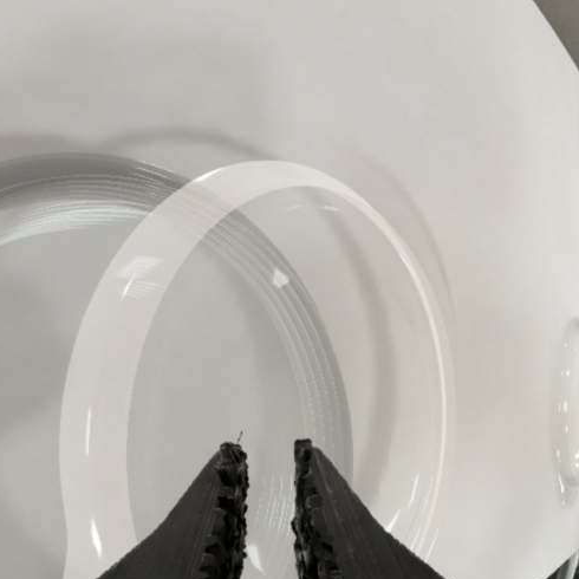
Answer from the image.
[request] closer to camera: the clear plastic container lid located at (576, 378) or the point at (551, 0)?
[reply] clear plastic container lid located at (576, 378)
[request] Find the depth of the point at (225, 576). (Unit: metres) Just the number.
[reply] 0.059
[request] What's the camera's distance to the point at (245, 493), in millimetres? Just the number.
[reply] 93
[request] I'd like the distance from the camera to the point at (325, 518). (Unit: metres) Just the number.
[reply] 0.063
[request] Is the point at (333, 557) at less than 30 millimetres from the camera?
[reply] no
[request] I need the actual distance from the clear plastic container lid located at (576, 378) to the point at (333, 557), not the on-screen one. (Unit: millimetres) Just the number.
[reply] 383
